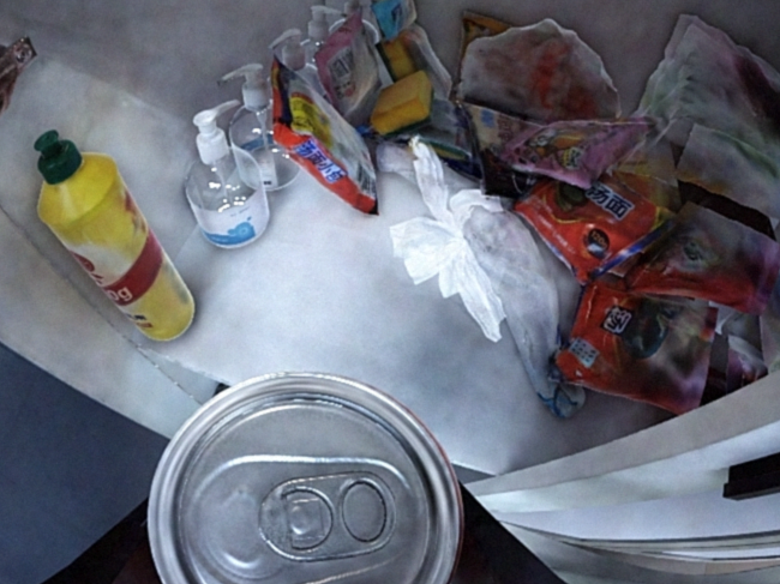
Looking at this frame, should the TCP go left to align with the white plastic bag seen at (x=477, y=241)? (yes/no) no
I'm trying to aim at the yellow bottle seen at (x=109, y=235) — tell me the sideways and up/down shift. left: 14.5 centimeters, up: 3.3 centimeters
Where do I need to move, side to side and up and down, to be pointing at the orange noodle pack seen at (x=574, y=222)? right: 23.0 centimeters, up: 2.2 centimeters
